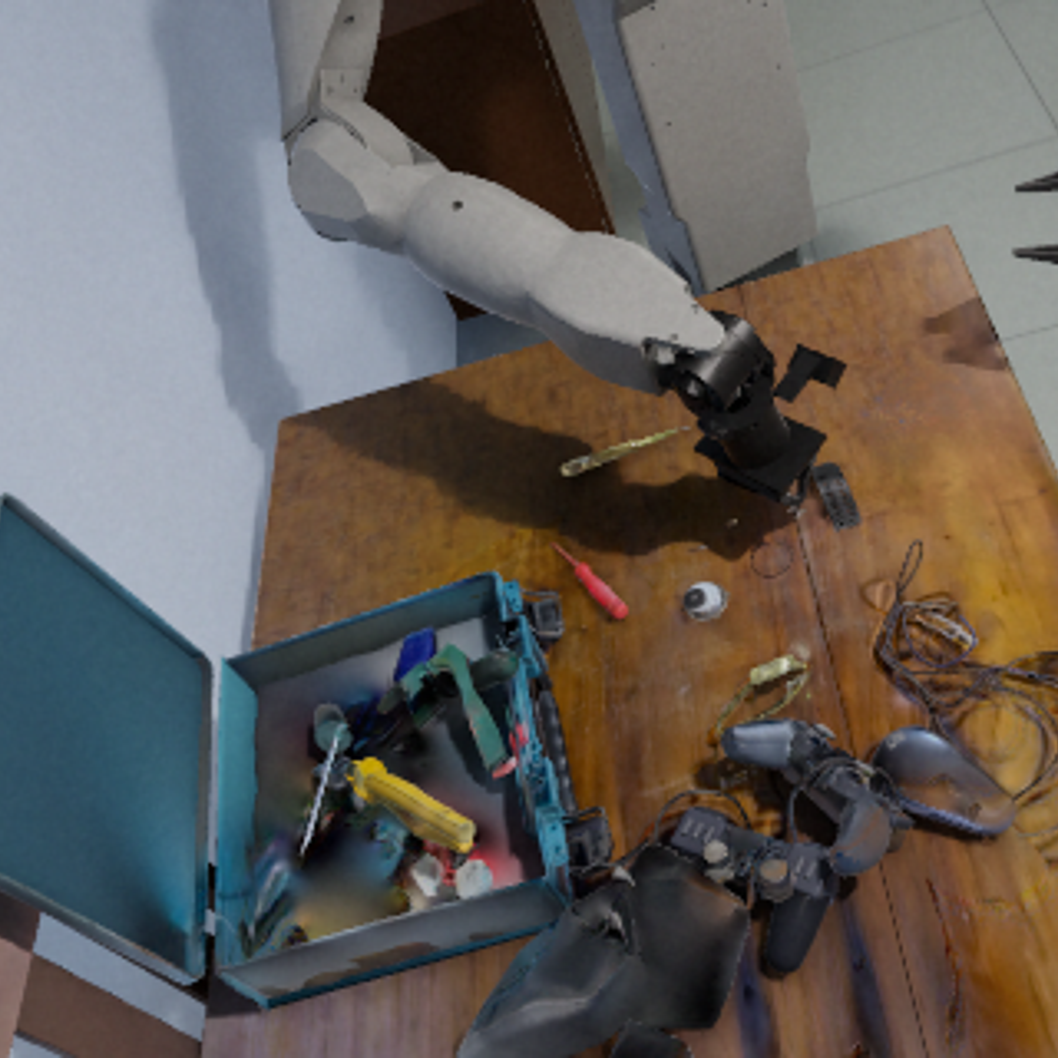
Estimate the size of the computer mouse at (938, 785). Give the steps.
True size ≈ 10.7 cm
Endpoints: (882, 738), (995, 833)
Apparent size = √((995 − 882)² + (833 − 738)²) = 148 px
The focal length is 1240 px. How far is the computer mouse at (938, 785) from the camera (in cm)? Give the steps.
Depth = focal length × true size / apparent size = 1240 × 10.7 / 148 = 89.6 cm
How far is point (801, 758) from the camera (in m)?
0.97
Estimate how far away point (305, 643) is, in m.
1.20
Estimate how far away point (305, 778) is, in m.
1.14
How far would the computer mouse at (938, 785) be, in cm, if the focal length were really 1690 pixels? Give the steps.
Depth = focal length × true size / apparent size = 1690 × 10.7 / 148 = 122.2 cm
